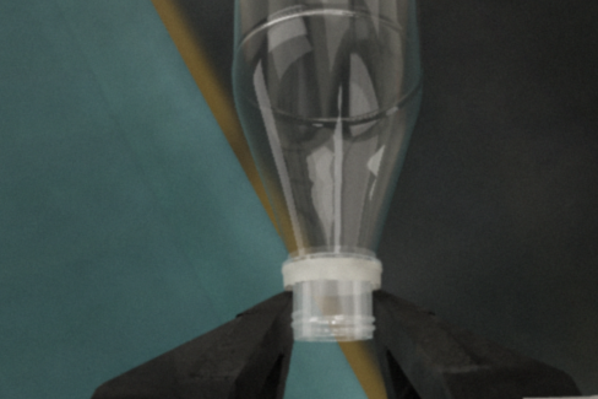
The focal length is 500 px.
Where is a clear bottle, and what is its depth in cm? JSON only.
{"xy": [336, 61], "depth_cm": 14.0}
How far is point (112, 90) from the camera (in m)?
0.364
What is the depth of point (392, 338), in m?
0.131
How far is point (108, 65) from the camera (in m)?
0.370
